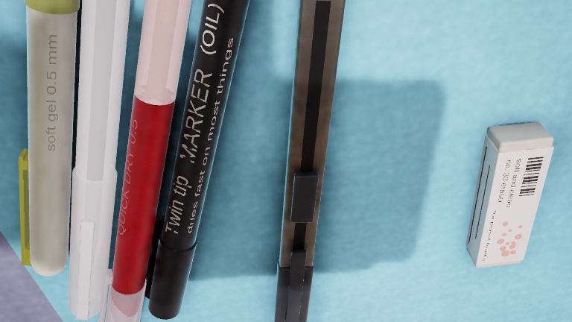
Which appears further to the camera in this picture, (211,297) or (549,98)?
(211,297)

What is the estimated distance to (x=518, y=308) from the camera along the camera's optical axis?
8.35 inches

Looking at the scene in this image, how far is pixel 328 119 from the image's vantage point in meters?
0.148

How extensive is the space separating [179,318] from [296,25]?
118 mm

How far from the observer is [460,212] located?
0.589ft

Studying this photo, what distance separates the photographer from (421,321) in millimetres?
211

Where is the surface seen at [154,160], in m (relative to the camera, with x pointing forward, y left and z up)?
(0.144, 0.035, 0.000)

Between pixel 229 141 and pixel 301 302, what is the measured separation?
68 mm

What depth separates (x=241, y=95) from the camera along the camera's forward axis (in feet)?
0.482

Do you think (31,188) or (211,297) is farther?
(211,297)

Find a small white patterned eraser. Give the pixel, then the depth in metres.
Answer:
(510, 183), 0.160 metres

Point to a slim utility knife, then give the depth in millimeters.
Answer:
[301, 180], 156 millimeters

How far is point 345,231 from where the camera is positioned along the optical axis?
180mm

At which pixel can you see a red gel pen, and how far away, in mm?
(140, 174), 145 mm

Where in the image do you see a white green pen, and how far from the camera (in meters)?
[50, 187], 0.145 meters

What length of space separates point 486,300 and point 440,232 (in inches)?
1.76

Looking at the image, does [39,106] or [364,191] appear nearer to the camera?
[39,106]

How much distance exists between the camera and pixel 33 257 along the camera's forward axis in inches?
6.33

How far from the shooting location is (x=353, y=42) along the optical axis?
141 millimetres

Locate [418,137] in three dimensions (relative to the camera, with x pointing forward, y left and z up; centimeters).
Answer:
(16.0, -3.9, 0.7)

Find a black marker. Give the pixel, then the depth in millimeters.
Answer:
(198, 104), 135 millimeters

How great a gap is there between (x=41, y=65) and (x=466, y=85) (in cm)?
11.0
